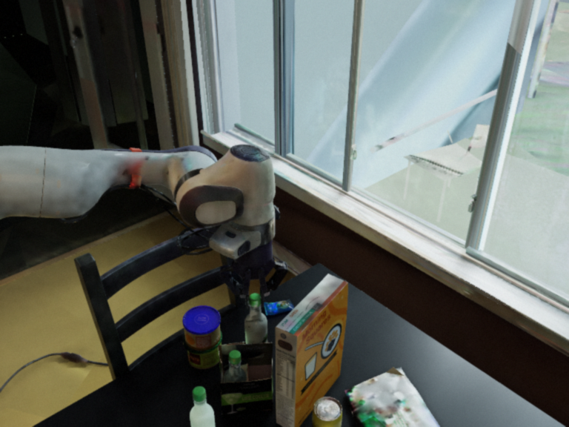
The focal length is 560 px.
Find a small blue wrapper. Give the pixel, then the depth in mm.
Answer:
(278, 308), 1502 mm

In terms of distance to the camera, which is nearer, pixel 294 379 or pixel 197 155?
pixel 197 155

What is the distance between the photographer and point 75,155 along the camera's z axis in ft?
2.876

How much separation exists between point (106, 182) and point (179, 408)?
583 millimetres

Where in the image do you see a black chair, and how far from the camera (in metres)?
(165, 300), 1.419 metres

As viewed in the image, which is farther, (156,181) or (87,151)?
(156,181)

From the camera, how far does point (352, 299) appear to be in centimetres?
155.5

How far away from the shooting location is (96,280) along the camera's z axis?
4.087ft

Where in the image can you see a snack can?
(204, 359)

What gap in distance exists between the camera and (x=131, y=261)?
1.324m

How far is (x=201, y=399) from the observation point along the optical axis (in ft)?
3.547

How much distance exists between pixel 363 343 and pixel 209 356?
1.270 ft

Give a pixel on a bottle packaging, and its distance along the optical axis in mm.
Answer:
(258, 376), 1251 mm

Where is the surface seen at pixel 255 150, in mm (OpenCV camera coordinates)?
(-51, -109, 973)

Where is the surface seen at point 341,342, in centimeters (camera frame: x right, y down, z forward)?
(12.7, 28.9, 125.2)

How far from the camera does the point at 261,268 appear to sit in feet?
3.599

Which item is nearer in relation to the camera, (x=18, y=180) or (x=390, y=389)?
(x=18, y=180)

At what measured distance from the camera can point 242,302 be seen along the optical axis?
1.568 meters

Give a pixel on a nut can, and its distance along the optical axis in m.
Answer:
(201,323), 1.298 m

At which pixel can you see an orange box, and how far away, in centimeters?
[314, 374], 118.1 centimeters

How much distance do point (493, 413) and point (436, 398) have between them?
124 mm

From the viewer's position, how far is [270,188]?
98.7 centimetres

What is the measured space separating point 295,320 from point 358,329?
429mm
